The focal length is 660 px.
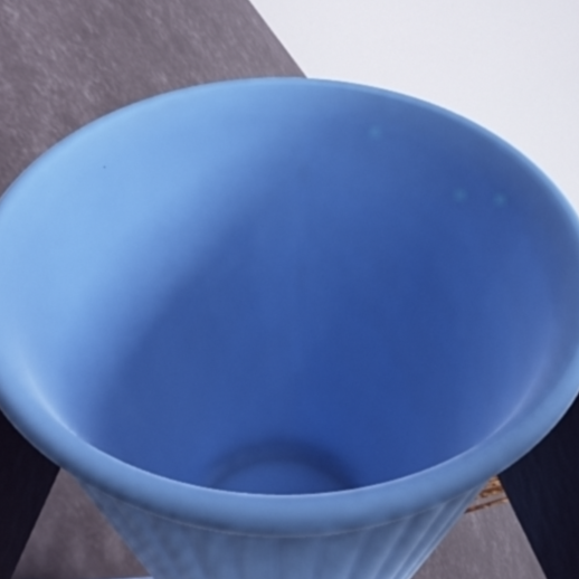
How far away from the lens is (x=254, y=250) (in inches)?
5.20

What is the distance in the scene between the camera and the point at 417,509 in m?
0.061

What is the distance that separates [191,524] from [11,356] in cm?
3.0

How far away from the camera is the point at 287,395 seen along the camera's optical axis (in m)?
0.161

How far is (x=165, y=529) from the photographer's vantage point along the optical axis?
0.070m

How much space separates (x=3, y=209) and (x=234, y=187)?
0.045 meters

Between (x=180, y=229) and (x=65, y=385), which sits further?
(x=180, y=229)

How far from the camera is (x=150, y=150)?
0.109 m

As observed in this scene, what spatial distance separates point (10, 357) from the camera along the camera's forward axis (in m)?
0.074

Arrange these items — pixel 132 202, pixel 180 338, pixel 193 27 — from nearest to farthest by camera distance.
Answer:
pixel 132 202
pixel 180 338
pixel 193 27

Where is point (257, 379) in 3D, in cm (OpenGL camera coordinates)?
(-0.8, -2.2, -15.7)

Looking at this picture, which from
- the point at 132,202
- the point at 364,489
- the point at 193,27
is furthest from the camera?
the point at 193,27

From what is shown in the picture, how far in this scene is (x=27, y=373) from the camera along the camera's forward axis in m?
0.076

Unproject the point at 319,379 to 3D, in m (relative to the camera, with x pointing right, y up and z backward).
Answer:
(0.007, -0.021, -0.155)

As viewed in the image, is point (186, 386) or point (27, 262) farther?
point (186, 386)

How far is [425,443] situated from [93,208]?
0.078 metres

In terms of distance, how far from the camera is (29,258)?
0.091 m

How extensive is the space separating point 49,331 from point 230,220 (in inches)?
1.71

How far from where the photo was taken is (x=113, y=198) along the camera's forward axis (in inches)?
4.26

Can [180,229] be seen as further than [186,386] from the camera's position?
No

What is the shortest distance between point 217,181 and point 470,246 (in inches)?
1.81

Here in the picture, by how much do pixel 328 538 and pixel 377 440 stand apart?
89mm

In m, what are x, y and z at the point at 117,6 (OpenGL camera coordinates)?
(-0.140, 0.230, -0.531)
